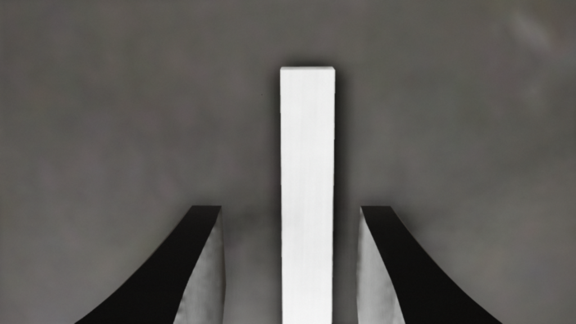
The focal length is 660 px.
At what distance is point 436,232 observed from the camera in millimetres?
147

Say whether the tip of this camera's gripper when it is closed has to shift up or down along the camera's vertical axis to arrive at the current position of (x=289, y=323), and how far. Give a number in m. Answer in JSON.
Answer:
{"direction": "down", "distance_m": 0.018}

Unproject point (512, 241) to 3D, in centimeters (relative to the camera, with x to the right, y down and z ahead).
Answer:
(5.0, 1.8, 14.8)

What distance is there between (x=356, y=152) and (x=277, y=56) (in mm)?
27

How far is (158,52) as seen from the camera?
0.138 metres

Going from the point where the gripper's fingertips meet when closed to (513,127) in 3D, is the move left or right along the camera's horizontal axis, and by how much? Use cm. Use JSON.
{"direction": "right", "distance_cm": 4.7}

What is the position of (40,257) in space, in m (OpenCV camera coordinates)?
(-0.056, 0.021, 0.149)

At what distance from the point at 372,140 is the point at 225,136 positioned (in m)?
0.032

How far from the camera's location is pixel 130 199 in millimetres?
146

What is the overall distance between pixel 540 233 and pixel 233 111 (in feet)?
0.239

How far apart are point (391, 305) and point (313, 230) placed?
41 mm

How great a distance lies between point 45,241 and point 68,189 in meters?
0.013

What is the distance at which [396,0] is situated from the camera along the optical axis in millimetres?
135

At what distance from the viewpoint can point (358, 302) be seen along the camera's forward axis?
13.5 centimetres

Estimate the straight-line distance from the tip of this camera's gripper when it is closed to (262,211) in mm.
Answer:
13

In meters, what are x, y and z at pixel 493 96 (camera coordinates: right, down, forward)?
(0.043, -0.014, 0.140)

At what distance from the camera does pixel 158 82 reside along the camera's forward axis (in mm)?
140

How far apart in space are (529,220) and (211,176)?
71 millimetres

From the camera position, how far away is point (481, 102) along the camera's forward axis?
14.0cm

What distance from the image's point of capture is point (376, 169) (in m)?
0.144

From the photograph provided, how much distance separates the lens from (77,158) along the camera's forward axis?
0.472 ft

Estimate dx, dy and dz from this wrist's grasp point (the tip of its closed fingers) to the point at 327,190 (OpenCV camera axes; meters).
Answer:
(0.008, -0.011, 0.002)
